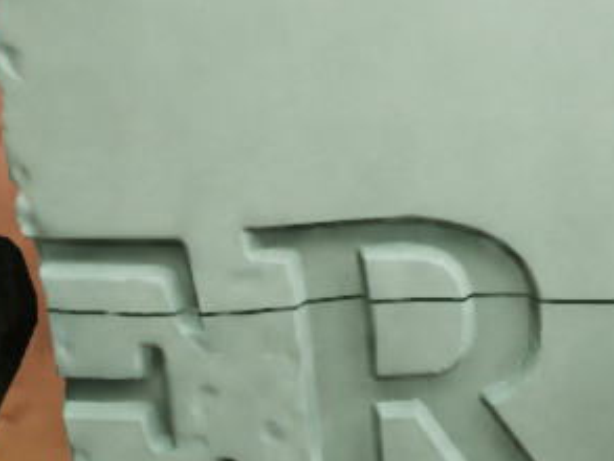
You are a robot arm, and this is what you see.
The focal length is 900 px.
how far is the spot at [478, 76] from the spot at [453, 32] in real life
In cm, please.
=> 0.4
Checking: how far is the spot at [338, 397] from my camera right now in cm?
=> 8.6
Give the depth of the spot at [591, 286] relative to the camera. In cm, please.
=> 7.8
